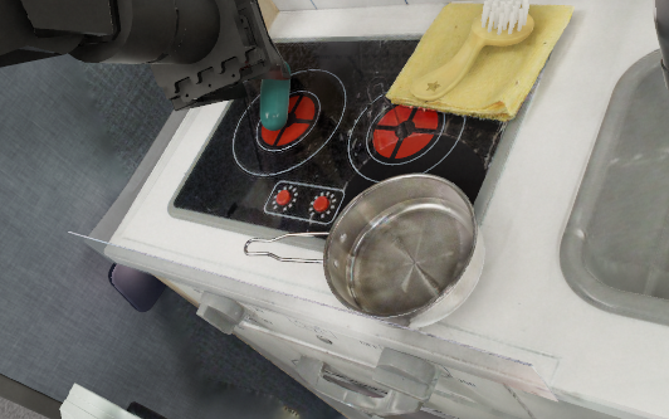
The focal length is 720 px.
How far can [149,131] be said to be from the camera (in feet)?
2.42

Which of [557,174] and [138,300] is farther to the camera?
[138,300]

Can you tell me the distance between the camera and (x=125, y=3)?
1.287ft

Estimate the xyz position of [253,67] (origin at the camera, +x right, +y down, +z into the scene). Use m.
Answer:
(-0.057, -0.100, 0.503)

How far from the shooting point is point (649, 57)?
17.80 inches

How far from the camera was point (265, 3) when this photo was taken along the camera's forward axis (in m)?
0.67

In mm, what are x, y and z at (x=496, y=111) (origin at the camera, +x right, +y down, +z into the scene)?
(107, -65, 484)

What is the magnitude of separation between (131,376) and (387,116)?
1.388 ft

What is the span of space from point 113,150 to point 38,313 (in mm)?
172

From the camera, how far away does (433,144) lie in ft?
1.64

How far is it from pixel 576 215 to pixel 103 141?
18.29 inches

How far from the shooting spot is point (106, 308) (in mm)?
728

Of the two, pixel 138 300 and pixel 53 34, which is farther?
pixel 138 300

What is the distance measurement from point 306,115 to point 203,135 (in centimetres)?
11.3

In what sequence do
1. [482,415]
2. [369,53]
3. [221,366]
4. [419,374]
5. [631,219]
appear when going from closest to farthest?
[631,219] < [419,374] < [482,415] < [369,53] < [221,366]

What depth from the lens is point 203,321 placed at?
83.6 cm

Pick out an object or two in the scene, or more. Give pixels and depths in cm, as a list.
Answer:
- yellow brush (494, 22): 49.8 cm
- teal green cylinder (270, 118): 57.4 cm
- silver metal pan (425, 225): 46.4 cm

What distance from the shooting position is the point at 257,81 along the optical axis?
64.0 centimetres
